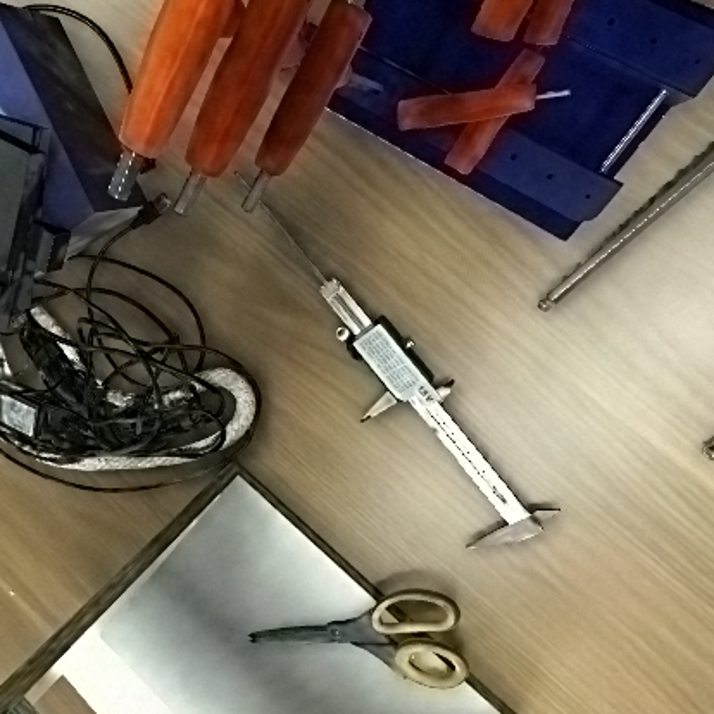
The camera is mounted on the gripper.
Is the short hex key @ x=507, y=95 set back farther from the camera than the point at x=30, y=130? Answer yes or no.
no

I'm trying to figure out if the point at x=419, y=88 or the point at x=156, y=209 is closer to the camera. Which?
the point at x=419, y=88

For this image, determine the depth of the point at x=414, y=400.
about 0.511 m

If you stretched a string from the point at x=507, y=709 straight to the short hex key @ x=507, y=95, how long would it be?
about 0.474 m

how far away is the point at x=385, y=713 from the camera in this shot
about 0.584 m

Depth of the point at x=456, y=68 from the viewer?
about 0.459 m

